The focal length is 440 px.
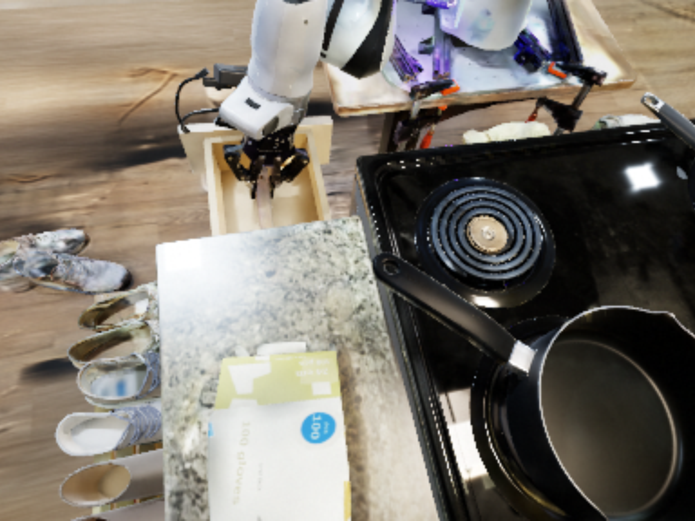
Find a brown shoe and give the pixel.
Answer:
(122, 471)

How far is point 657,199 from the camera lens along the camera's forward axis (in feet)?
2.065

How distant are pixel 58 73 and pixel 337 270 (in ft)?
6.031

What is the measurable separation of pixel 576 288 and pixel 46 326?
148.7 cm

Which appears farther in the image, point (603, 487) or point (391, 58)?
point (391, 58)

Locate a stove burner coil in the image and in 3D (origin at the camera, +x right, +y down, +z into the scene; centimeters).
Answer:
(480, 230), at (17.5, -3.9, 57.3)

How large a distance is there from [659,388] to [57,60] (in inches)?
89.27

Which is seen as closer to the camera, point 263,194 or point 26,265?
point 263,194

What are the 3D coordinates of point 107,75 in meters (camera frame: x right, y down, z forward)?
(-0.967, -0.751, 1.848)

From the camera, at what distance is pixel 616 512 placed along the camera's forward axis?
435mm

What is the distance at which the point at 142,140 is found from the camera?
1722mm

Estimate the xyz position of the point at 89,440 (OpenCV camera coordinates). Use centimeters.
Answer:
(-47.9, 33.6, 85.2)

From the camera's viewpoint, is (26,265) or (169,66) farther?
(169,66)

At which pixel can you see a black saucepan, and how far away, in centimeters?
(589,433), 46.6 centimeters

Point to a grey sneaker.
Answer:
(47, 277)

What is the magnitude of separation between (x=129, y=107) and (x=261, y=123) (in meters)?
1.483

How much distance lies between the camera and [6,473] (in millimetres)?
1231

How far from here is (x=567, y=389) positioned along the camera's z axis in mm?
484

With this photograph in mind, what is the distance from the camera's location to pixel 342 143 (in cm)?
178.0

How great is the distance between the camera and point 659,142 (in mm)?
678

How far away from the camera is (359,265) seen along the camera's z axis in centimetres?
61.4
